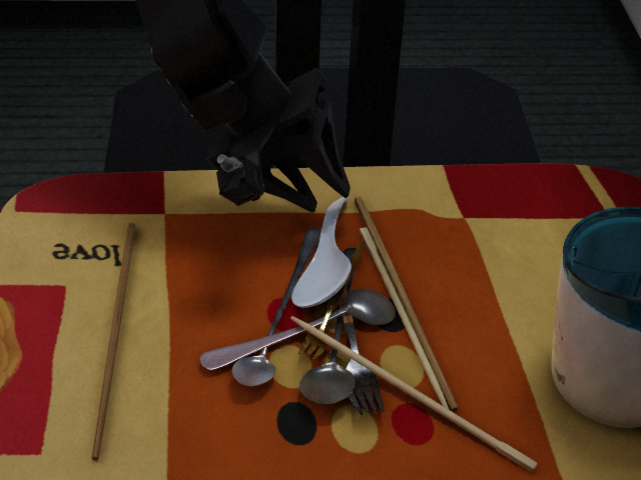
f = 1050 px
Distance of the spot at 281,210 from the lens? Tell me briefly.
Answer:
I'd estimate 93.6 cm.
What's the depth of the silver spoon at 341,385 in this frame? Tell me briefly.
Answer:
It's roughly 77.8 cm from the lens.
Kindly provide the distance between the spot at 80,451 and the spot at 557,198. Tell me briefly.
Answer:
48.3 cm or so.
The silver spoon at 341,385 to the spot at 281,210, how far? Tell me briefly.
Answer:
Roughly 21.3 cm in a straight line.
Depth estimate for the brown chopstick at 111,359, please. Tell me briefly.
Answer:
That's 79.2 cm.
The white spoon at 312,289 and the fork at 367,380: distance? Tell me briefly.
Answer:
Around 10.1 cm.
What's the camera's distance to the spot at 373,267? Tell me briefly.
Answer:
Around 88.5 cm.
